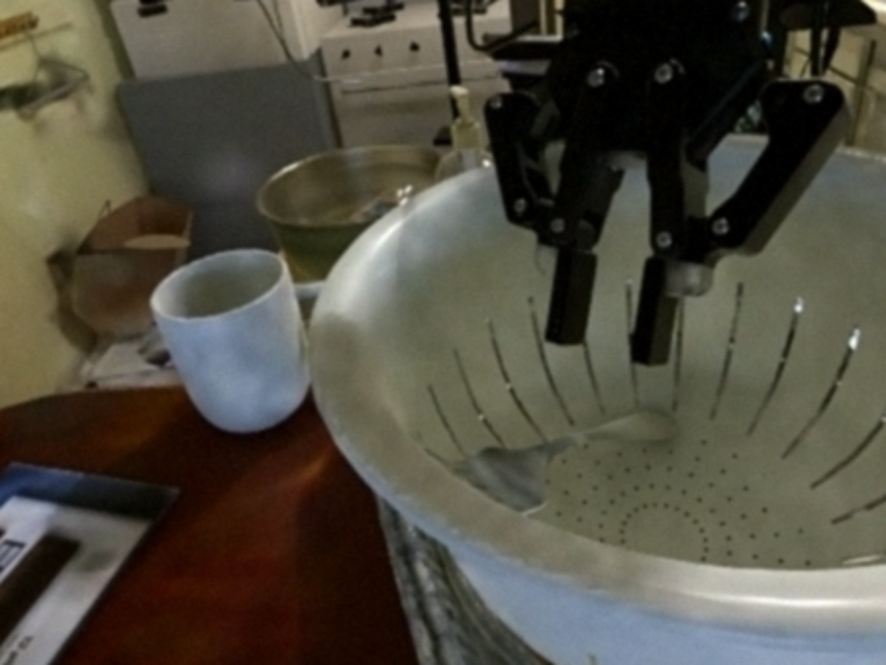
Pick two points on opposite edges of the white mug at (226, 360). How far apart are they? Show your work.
Physical size ~ 11.3 cm
Opposite edges: (217, 425), (243, 251)
Apparent size = sqrt((243 - 217)**2 + (425 - 251)**2) = 176 px
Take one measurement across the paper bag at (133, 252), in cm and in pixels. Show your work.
Physical size ~ 53.7 cm
Opposite edges: (92, 329), (162, 198)
Apparent size = sqrt((162 - 92)**2 + (329 - 198)**2) = 149 px
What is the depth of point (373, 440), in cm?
17.2
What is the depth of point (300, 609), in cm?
31.1
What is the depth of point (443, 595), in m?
0.25
